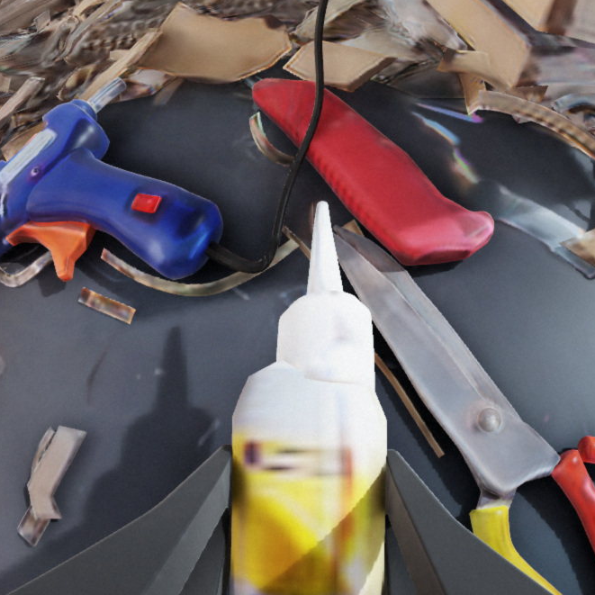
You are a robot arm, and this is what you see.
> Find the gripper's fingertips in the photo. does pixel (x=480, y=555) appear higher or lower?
Lower.
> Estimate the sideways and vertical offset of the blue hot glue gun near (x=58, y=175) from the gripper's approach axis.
Left 10.2 centimetres, up 5.5 centimetres.
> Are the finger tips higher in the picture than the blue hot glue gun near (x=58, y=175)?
No.
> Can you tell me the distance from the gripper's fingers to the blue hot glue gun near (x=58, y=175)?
About 14.5 centimetres.
